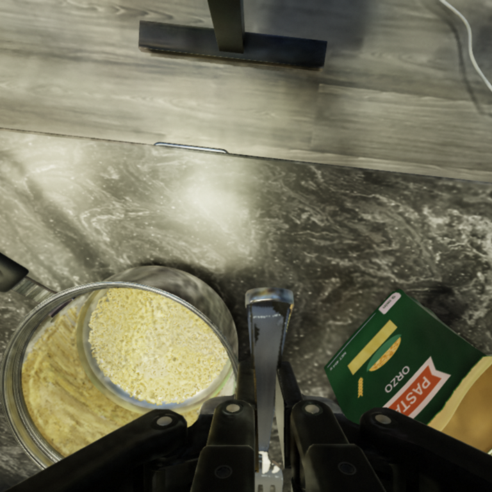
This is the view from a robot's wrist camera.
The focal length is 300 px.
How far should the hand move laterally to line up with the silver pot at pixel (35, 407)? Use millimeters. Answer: 174 mm to the left or so.
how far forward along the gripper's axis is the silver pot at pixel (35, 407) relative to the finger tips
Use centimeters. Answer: Something like 10.2 cm.
